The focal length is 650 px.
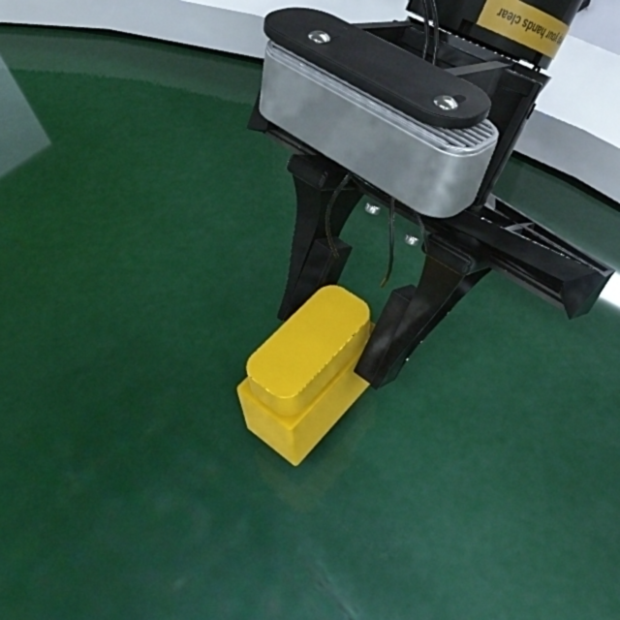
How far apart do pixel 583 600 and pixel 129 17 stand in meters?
0.493

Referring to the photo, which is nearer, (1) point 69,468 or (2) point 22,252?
(1) point 69,468

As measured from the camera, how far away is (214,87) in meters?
0.484

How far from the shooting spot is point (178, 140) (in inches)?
17.75

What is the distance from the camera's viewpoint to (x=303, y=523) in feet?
0.967

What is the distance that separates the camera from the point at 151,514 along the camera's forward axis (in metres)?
0.300

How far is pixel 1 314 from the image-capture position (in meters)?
0.371

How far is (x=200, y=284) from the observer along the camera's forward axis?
1.237ft

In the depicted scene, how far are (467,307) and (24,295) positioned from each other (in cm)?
25.2

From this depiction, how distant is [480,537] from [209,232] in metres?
0.230

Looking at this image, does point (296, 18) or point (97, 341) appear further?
point (97, 341)

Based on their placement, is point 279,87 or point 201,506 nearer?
point 279,87

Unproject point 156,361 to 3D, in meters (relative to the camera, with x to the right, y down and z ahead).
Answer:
(-0.082, 0.028, 0.348)

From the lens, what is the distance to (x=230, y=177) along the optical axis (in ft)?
1.402

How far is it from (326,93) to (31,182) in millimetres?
318

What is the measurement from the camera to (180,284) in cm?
37.8

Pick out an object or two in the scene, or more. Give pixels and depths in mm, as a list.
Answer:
- yellow block (319, 338): 271 mm

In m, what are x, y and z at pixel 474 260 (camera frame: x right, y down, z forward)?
(0.059, -0.018, 0.234)
